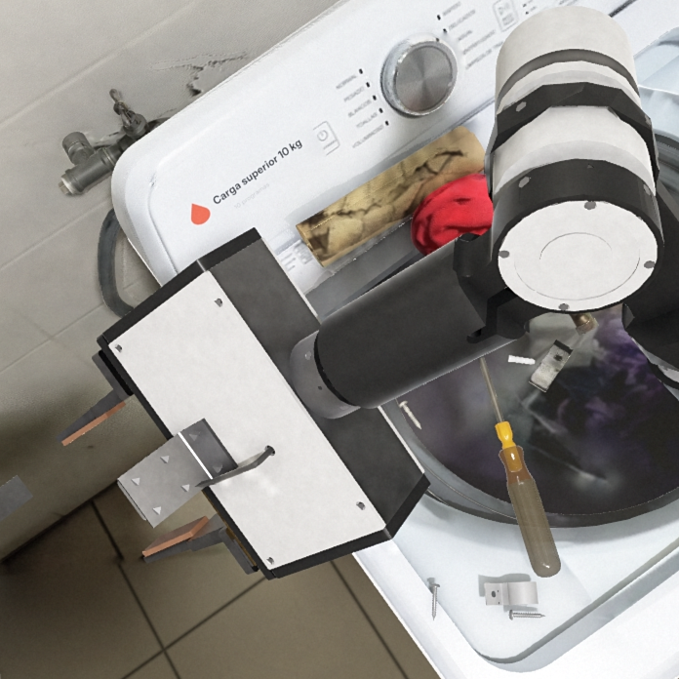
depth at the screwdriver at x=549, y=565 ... 670 millimetres
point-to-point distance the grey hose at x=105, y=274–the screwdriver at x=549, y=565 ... 546 millimetres
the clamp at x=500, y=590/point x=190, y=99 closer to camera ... the clamp at x=500, y=590
